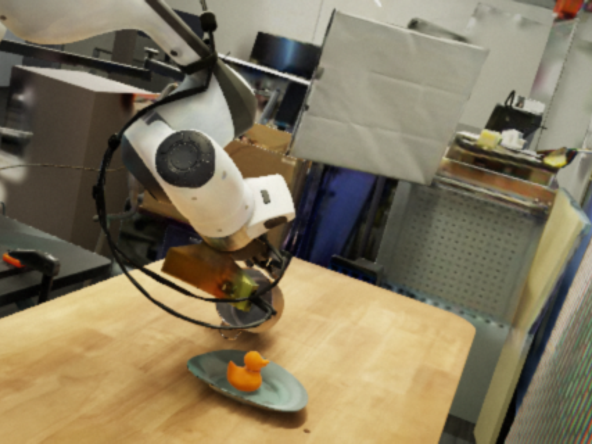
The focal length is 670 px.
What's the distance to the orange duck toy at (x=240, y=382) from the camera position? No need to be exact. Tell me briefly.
The depth is 3 feet.
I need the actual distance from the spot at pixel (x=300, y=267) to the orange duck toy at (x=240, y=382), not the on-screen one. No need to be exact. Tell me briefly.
roughly 2 feet
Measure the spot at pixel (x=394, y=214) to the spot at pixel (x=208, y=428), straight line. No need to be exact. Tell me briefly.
Around 6 feet.
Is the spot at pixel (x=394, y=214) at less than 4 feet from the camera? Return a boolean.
False
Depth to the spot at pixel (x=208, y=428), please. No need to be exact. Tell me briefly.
Roughly 3 feet from the viewpoint.
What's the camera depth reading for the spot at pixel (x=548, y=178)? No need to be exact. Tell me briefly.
It's about 8 feet away.
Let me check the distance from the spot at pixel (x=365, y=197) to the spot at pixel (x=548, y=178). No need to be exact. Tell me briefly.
2 feet
